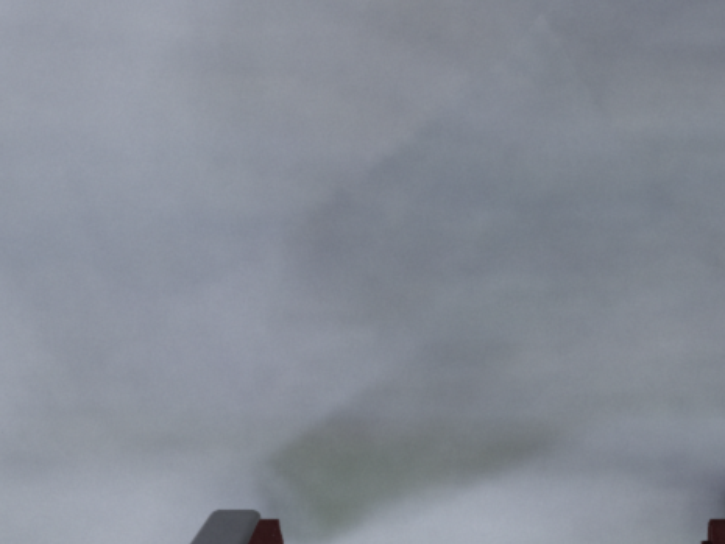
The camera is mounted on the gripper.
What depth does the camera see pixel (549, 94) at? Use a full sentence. The range from the camera to pixel (549, 94) is 6.8 cm.
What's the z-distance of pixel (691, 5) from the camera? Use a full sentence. The distance from the camera to pixel (691, 5) is 6.3 cm.
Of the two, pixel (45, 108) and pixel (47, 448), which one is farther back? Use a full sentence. Given pixel (45, 108) and pixel (47, 448), the farther one from the lens is pixel (47, 448).
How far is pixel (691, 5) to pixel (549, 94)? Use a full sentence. As the crow flies, pixel (691, 5) to pixel (549, 94) is 1.2 cm.
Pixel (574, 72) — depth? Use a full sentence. The photo places pixel (574, 72) at a depth of 6.7 cm.
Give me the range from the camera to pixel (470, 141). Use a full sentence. The photo places pixel (470, 141) at a depth of 7.1 cm.
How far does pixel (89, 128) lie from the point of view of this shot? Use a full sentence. Relative to the camera, pixel (89, 128) sits at a depth of 8.1 cm.
